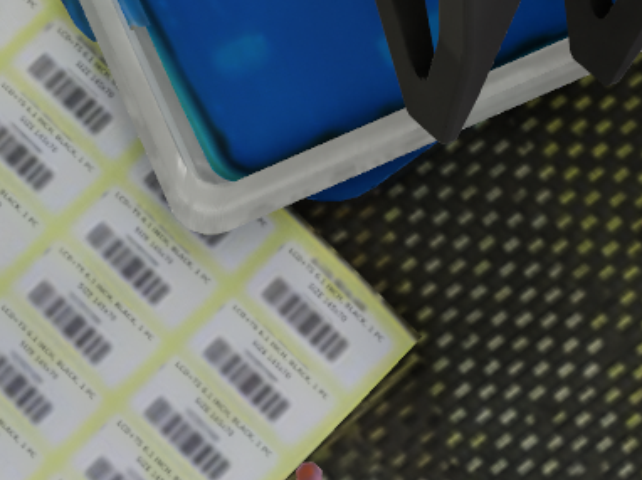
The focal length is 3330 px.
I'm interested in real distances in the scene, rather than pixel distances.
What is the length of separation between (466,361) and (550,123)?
0.064 m

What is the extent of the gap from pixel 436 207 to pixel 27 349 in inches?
4.17

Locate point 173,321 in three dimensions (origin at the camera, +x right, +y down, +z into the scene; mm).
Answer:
(-36, 20, 811)

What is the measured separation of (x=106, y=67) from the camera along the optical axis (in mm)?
827

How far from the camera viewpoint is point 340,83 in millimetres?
820

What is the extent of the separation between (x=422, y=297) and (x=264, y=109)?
6.1 centimetres

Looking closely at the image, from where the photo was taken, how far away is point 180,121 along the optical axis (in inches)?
32.34

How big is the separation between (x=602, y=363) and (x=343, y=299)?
0.065 m

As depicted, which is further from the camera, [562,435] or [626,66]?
[562,435]

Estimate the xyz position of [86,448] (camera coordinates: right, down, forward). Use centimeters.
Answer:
(-5.7, 5.1, 80.6)

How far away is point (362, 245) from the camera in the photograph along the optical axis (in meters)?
0.817

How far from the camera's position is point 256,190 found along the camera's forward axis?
0.805 metres

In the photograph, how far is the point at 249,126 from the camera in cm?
81.8

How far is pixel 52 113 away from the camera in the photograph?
0.826m

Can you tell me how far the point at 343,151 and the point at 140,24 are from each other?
6.2 centimetres

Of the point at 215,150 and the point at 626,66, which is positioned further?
the point at 215,150

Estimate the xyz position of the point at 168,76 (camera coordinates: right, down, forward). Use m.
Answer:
(-0.038, -0.041, 0.823)

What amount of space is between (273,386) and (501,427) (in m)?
0.056

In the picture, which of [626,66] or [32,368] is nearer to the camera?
[626,66]

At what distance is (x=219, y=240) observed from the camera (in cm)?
81.5

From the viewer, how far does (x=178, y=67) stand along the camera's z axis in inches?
32.41
